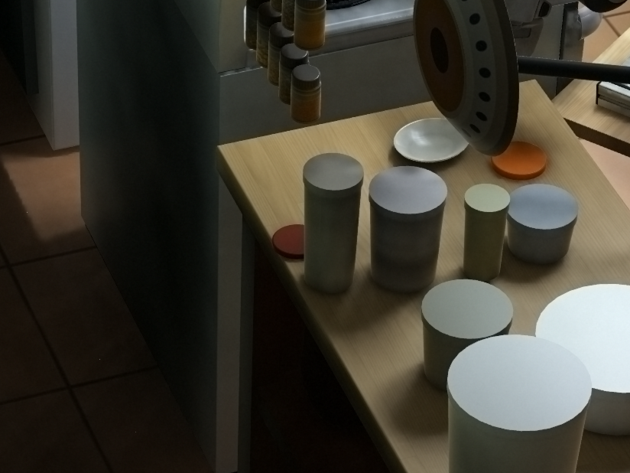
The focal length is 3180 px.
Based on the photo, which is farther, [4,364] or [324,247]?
[4,364]

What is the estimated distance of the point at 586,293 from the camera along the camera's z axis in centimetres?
434.5

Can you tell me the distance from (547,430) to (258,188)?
2.748ft

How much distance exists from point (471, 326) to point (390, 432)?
0.178 metres

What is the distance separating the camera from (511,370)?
405.2 centimetres

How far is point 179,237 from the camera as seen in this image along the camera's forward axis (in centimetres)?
535.5

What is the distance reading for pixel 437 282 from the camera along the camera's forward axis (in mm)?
4497

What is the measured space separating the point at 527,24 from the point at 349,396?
698 mm

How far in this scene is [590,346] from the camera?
4260 mm

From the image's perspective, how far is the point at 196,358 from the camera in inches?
213.16

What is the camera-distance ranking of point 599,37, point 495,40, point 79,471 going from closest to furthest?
point 495,40 → point 79,471 → point 599,37

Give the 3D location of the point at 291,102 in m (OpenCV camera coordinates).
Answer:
(-0.032, -0.186, 4.429)

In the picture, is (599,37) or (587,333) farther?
(599,37)

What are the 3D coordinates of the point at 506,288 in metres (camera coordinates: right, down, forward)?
(0.271, 0.073, 4.491)

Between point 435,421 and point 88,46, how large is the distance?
1.624 meters

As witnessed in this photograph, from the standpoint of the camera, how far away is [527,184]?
4.677m

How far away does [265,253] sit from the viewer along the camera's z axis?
4.598 m
